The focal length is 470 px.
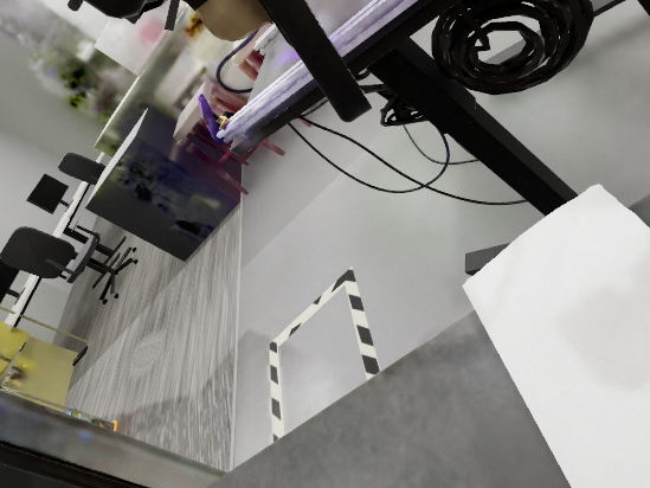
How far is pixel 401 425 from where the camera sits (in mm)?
238

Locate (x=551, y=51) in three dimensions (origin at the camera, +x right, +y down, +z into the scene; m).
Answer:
(0.303, -0.271, 0.675)

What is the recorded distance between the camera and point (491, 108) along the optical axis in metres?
1.63

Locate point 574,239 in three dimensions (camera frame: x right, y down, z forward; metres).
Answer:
(0.098, -0.004, 0.210)

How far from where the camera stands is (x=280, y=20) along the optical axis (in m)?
0.09

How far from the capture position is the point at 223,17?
8.8 cm

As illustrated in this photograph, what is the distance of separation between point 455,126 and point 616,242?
674mm

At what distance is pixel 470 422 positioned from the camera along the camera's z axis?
214 millimetres

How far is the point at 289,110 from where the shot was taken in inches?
28.30

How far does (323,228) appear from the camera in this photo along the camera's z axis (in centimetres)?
208.2

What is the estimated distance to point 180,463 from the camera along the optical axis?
650 mm

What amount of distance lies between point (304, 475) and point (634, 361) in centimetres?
16.8

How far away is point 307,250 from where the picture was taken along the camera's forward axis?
2.10 m

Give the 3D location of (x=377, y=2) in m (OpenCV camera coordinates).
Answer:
(0.058, -0.293, 0.549)

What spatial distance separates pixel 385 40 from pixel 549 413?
0.50m
